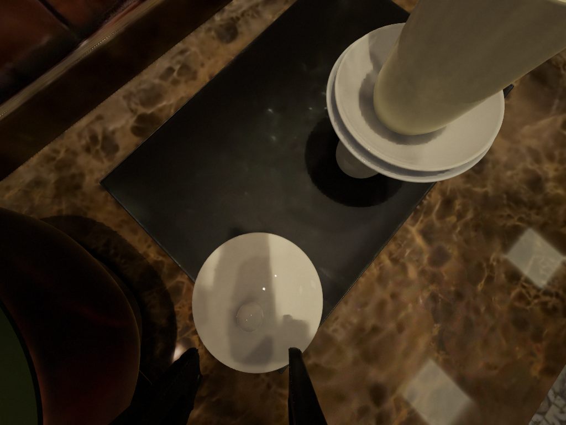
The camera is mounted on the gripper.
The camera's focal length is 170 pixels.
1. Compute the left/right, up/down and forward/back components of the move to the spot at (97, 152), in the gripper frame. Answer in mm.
Measured from the fingertips in the gripper frame, the spot at (97, 152) lies 290 mm to the left, 109 mm up and 241 mm forward.
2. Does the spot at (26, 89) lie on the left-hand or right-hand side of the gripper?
It's left for the spot at (26, 89).
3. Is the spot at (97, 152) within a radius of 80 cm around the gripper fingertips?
yes
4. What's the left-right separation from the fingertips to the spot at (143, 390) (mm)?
156 mm to the left, more or less.
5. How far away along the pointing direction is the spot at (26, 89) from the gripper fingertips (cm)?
21.5 cm.
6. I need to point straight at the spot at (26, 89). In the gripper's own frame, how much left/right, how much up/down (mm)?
You'd move 338 mm to the left and 190 mm up.
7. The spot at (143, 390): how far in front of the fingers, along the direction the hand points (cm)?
9.3 cm or so.
